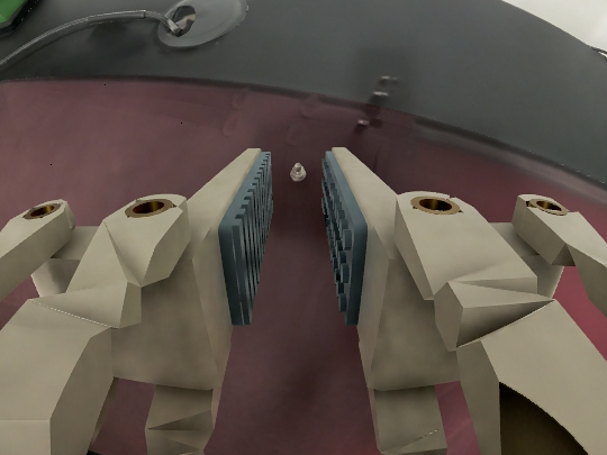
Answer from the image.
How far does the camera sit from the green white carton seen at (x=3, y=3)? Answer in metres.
Roughly 0.154 m.

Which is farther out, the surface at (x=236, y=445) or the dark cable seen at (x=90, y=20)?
The dark cable seen at (x=90, y=20).

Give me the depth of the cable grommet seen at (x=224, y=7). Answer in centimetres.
Roughly 15.8 cm.

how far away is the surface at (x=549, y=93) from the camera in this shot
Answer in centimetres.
Roughly 14.8 cm.

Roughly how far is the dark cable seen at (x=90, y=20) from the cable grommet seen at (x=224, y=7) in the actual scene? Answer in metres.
Roughly 0.092 m.

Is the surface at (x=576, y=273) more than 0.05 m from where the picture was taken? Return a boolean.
True

